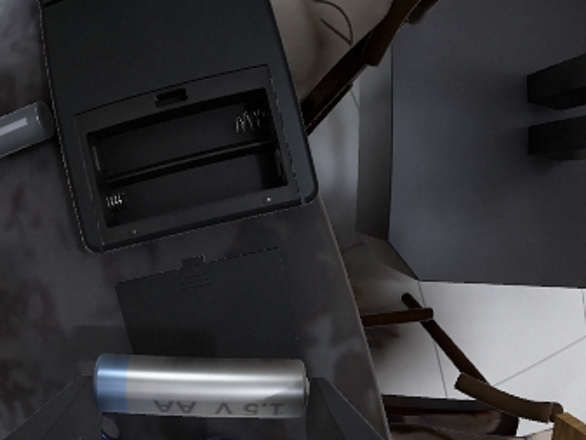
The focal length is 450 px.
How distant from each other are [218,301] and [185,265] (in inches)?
0.69

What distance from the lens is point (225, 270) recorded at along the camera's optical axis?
0.511ft

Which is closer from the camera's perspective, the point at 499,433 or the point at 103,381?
the point at 103,381

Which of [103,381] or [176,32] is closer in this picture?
[103,381]

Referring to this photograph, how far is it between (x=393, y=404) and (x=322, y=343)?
0.406 metres

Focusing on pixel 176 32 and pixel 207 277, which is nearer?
pixel 176 32

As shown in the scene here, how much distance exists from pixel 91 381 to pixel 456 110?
0.733 meters

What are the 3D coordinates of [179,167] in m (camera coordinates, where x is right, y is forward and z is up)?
(-0.037, 0.144, 0.018)

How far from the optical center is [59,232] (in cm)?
15.0

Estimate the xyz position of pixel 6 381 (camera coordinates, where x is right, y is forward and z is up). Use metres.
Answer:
(-0.118, 0.149, -0.064)

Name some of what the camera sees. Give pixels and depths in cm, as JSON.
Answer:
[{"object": "black battery-powered gadget", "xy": [169, 96], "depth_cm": 13.6}]

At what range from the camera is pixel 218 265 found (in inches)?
6.12

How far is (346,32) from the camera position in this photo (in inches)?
16.39

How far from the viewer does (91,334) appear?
0.502 ft

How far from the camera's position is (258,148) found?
147 millimetres

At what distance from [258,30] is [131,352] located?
12.2 cm

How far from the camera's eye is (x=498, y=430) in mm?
519

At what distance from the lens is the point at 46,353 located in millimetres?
151
